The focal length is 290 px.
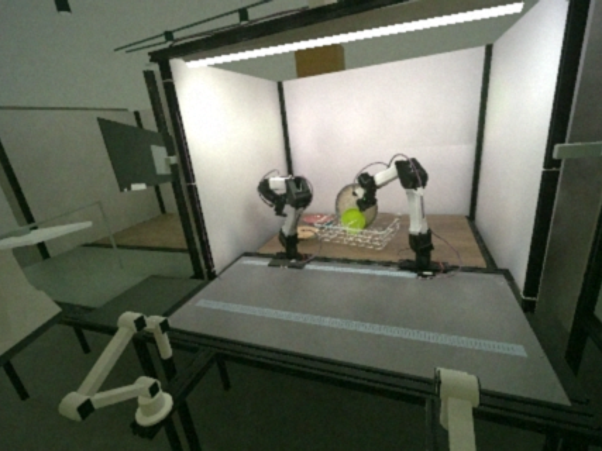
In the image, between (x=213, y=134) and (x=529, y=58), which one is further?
(x=213, y=134)

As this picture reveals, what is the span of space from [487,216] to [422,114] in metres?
0.703

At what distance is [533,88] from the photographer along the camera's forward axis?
95.5cm

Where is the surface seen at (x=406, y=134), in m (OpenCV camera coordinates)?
(0.662, -0.572, 1.801)

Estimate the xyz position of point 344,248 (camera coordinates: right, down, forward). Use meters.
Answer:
(0.230, 0.121, 1.516)

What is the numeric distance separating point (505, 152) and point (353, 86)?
3.211ft

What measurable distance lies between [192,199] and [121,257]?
85.5 centimetres

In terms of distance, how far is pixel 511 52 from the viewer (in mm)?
1197

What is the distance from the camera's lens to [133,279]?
1.427 meters

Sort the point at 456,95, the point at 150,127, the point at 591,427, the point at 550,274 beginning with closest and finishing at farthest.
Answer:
the point at 591,427, the point at 550,274, the point at 456,95, the point at 150,127

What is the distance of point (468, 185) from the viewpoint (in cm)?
177.6

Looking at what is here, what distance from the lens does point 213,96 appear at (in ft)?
4.399

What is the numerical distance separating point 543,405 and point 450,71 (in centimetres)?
162.9

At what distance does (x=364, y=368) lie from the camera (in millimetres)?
775

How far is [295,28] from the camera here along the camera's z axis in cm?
84.4

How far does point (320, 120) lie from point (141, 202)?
1.705m

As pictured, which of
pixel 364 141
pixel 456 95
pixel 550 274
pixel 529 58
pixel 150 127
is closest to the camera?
pixel 529 58

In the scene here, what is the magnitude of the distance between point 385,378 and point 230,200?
3.533ft

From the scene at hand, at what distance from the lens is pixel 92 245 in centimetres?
200.9

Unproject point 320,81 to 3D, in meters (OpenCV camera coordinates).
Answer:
(0.128, -0.943, 1.872)

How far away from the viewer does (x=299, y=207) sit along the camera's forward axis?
49.64 inches

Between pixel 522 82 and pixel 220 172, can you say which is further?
pixel 220 172

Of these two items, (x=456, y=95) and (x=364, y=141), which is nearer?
(x=456, y=95)
